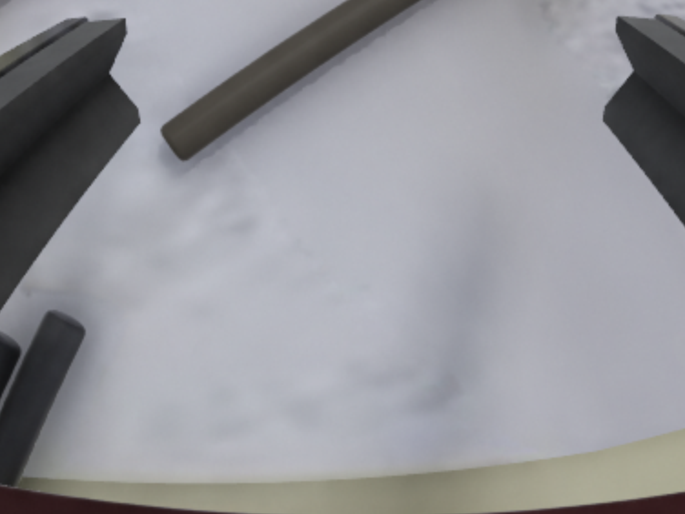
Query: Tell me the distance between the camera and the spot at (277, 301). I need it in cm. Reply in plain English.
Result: That's 14.7 centimeters.
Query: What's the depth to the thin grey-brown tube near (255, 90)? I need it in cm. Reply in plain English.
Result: Approximately 14.1 centimeters.
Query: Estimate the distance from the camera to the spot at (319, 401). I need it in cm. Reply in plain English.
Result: The depth is 14.5 centimeters.
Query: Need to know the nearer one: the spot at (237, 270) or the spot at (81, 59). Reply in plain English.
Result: the spot at (81, 59)
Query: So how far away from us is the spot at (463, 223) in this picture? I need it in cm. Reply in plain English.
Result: Maybe 15.1 centimeters.
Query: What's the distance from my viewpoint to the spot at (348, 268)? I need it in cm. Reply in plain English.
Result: It's 14.9 centimeters away.
